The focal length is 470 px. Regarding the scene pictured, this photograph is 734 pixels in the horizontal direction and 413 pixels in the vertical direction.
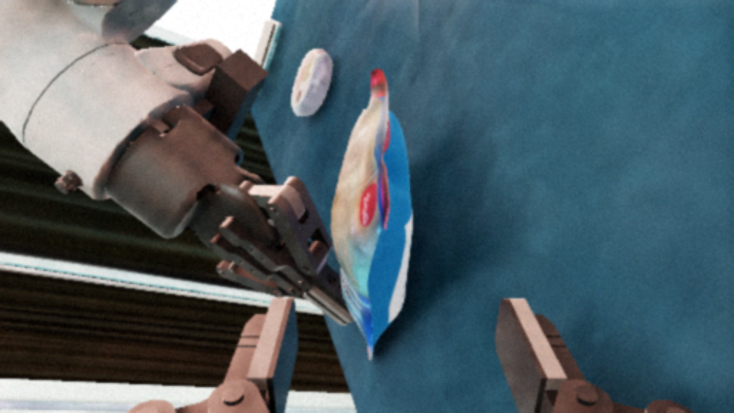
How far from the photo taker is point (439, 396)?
24.7cm

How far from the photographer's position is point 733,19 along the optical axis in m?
0.161

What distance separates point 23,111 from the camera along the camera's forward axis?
0.827 ft

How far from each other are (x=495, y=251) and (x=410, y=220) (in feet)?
0.169

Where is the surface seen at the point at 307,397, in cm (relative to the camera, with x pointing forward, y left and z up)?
(57.8, 7.3, -23.6)

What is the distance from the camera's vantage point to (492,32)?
11.01 inches

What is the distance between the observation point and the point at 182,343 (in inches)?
28.45

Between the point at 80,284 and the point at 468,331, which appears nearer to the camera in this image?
the point at 468,331

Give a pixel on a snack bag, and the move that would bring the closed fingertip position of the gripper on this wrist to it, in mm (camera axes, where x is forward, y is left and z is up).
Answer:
[370,287], offset (75, 8, -2)

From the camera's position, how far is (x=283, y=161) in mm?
616

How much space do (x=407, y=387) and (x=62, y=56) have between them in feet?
0.871

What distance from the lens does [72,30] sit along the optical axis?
264 millimetres

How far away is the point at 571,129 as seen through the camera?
0.693 feet

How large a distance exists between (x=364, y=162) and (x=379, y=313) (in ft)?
0.307

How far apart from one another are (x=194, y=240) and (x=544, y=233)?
0.978m

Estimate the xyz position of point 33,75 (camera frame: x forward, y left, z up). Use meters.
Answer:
(0.249, 0.177, 0.070)

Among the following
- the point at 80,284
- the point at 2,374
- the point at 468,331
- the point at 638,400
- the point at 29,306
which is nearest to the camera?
the point at 638,400

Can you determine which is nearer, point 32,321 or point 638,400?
point 638,400
